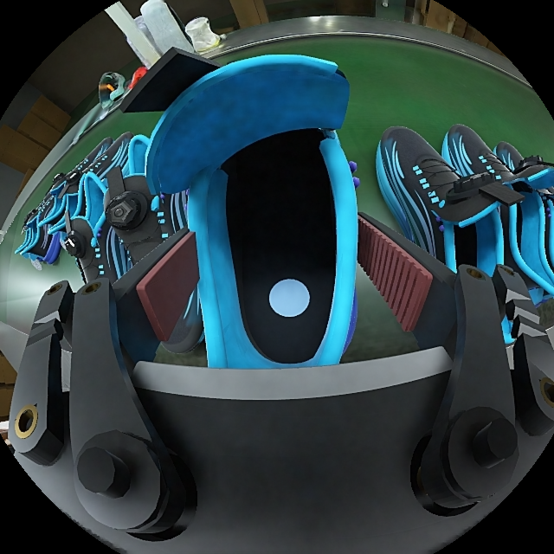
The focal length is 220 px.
- estimated depth of the shoe at pixel 299,260: 15.1 cm
- estimated depth of the spot at pixel 304,42: 32.7 cm
- estimated 3D distance, the shoe at pixel 299,260 to the spot at pixel 338,317: 7.3 cm
